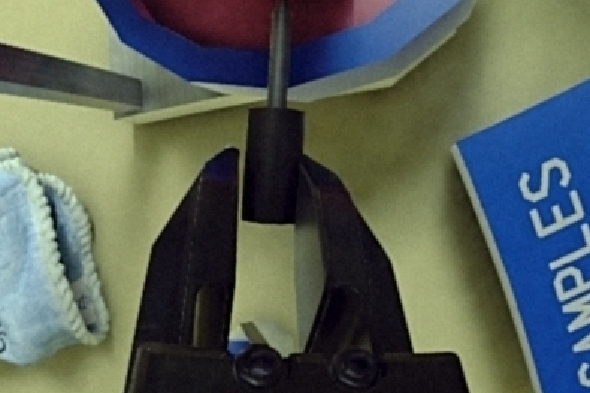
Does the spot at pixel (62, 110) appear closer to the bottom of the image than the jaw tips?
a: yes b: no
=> b
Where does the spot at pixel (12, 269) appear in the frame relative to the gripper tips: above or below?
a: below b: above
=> a
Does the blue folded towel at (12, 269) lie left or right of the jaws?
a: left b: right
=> a
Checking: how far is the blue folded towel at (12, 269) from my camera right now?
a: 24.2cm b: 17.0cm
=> a
